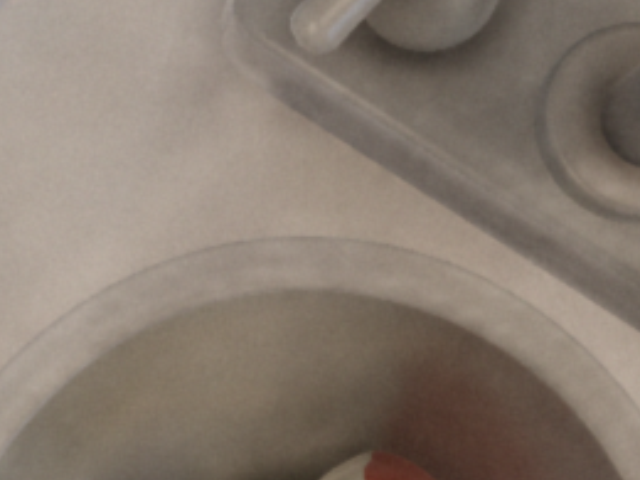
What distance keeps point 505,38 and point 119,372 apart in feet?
0.348

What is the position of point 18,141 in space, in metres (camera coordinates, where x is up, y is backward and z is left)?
(0.020, -0.178, 0.062)

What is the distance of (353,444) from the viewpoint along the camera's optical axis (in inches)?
8.83

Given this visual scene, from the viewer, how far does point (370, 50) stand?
167 millimetres

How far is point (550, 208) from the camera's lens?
16.5 cm

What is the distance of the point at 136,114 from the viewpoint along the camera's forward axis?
0.589 feet

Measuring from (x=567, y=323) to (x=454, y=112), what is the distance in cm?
5.0

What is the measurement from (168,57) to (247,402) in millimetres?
87

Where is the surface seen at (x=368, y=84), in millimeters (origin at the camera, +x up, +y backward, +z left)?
(30, -166, -9)

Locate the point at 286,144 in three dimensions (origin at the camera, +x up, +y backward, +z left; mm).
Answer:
(20, -180, 7)

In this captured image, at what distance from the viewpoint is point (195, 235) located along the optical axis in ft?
0.582

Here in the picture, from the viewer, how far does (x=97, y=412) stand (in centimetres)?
19.4

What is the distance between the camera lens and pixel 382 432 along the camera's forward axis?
0.221 m

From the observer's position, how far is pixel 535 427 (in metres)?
0.193

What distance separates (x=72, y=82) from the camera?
180 mm
